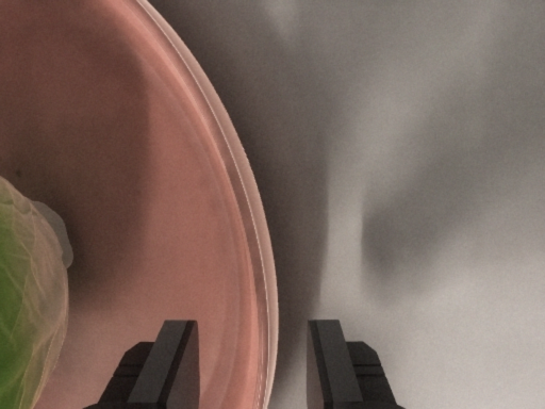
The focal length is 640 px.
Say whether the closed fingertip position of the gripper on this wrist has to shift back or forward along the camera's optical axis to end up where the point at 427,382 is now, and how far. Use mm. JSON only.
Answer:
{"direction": "forward", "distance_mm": 22}

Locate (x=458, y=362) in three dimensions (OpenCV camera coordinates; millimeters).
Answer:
(45, 38, 155)

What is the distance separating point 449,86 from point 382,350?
0.07 metres

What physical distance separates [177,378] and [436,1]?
96 millimetres

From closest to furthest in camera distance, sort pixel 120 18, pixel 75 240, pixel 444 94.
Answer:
1. pixel 444 94
2. pixel 120 18
3. pixel 75 240

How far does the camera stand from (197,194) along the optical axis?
0.588 ft

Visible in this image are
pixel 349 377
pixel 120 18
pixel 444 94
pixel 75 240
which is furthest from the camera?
pixel 75 240

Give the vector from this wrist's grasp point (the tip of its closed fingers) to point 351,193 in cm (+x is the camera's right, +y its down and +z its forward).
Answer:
(2.4, -3.9, 2.2)

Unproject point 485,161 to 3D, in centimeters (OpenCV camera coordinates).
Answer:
(4.7, -1.0, 14.2)

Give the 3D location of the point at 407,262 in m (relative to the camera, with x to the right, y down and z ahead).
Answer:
(0.033, 0.014, 0.156)

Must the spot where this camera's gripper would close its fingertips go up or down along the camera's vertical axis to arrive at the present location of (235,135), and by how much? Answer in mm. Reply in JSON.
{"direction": "up", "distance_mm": 53}

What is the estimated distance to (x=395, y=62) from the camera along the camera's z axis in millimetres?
147

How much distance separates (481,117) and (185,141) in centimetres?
7.9

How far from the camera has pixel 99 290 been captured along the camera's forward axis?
8.21 inches

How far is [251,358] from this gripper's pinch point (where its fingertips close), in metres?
0.02

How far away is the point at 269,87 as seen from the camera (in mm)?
165

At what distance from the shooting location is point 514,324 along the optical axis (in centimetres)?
14.6

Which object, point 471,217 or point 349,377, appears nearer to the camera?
point 349,377

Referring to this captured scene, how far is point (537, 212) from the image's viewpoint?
138 millimetres

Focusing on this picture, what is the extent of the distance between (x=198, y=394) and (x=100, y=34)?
0.10 m

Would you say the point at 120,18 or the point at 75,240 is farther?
the point at 75,240

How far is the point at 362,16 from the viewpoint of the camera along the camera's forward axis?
5.85 inches

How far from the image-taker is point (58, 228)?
0.20m

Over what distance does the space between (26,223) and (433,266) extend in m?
0.11

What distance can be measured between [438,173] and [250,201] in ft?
0.14

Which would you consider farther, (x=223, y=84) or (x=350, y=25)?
(x=223, y=84)

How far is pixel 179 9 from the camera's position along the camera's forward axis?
174 mm
